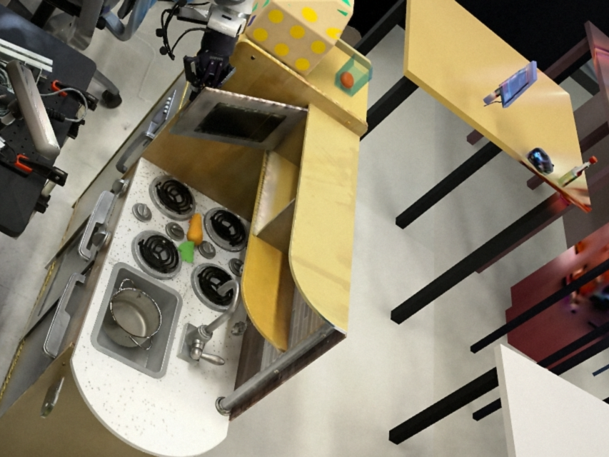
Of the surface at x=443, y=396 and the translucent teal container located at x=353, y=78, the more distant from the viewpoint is the surface at x=443, y=396.
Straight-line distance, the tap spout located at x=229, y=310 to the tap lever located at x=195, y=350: 0.12 meters.
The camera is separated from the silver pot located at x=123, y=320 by 2.02 meters.
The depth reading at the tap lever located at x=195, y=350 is 1.95 meters.
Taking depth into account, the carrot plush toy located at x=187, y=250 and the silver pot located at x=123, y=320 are 0.25 meters apart.
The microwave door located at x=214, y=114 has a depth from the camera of 1.98 meters.
